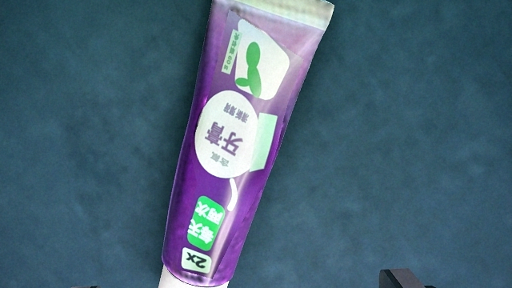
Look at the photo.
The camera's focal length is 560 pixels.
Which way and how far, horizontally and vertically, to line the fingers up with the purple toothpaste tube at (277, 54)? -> Right by 1.6 centimeters, then up by 6.7 centimeters.
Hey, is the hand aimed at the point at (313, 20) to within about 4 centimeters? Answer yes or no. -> No.
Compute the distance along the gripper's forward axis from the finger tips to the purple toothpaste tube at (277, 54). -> 9.9 centimeters.
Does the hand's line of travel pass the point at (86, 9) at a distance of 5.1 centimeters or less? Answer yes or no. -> No.
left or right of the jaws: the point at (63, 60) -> Left.
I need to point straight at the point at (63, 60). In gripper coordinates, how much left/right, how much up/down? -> Left by 8.1 centimeters, then up by 6.5 centimeters.
